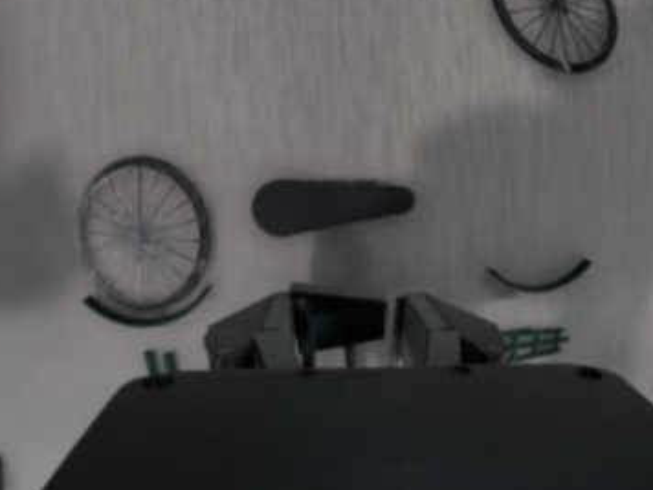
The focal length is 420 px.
how far left or right do the fingers have to go to be in line with the spoked wheel at pixel (193, 195)
Use cm. Format: JSON Use signs: + is right.
Answer:
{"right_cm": -6.1}
In image space from the wrist cam, does the gripper go up or down toward the spoked wheel at pixel (193, 195)? Format: JSON
Answer:
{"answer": "up"}
How much more must the gripper move forward for its fingers to be level with the spoked wheel at pixel (193, 195) in cm? Format: JSON
Answer:
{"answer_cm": 1.9}
